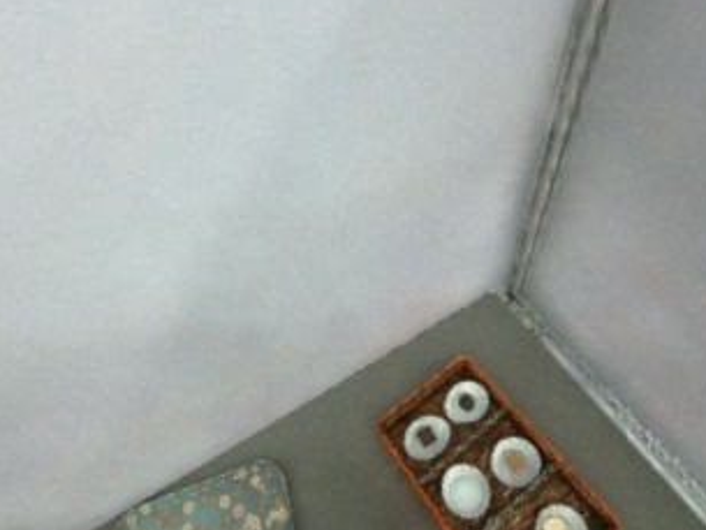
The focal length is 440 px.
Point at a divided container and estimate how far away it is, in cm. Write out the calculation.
Location: (501, 514)
Opposite edges: (449, 529), (541, 444)
Apparent size = √((541 - 449)² + (529 - 444)²) = 125 px
Real size ≈ 19.4 cm
Distance from the camera = focal length × real size / apparent size = 440 × 19.4 / 125 = 68.3 cm
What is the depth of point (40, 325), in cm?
41.5
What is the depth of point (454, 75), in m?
0.471
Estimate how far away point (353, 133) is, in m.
0.453
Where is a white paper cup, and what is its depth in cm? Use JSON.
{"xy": [473, 494], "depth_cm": 70.0}
